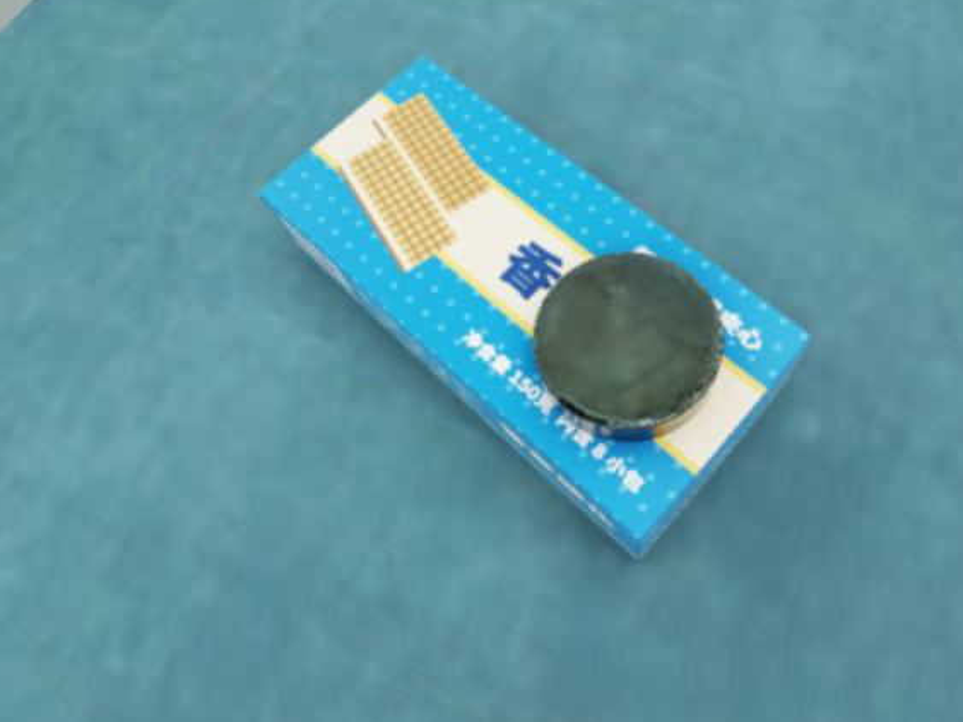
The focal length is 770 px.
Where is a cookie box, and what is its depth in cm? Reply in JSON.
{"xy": [394, 195], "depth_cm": 31.1}
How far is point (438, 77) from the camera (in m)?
0.34
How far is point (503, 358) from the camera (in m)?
0.28
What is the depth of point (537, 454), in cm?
27.5
